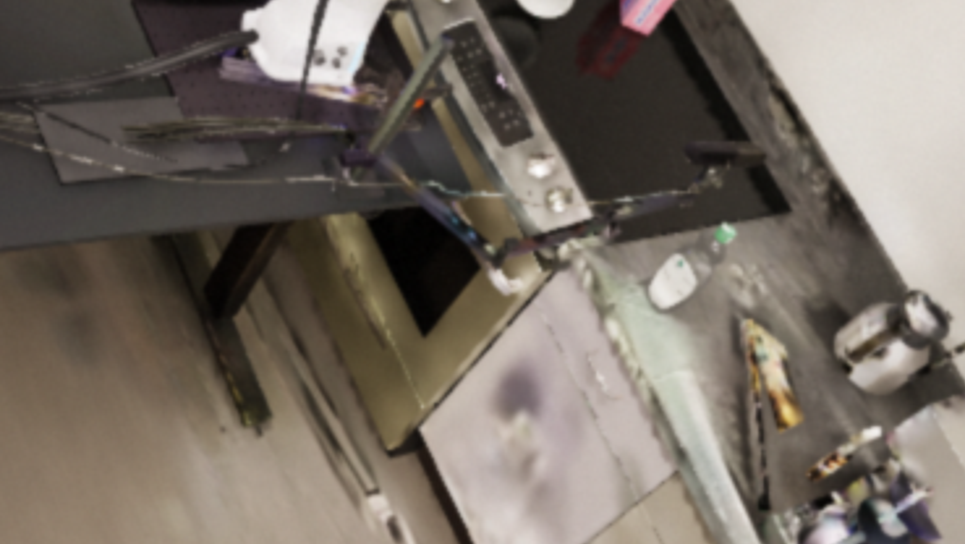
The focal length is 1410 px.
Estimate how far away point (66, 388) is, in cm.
301.8
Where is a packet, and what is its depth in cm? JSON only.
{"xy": [780, 406], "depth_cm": 262.9}
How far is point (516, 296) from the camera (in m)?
2.745
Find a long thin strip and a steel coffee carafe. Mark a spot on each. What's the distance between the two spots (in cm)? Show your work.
Long thin strip: at (762, 479), depth ≈ 250.6 cm
Steel coffee carafe: at (893, 330), depth ≈ 265.1 cm
Difference across the image ≈ 38.9 cm
Depth difference = 265.1 - 250.6 = 14.5 cm
Total distance = √(difference across the image² + depth difference²) = √(38.9² + 14.5²) = 41.5 cm
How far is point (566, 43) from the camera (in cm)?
284.9
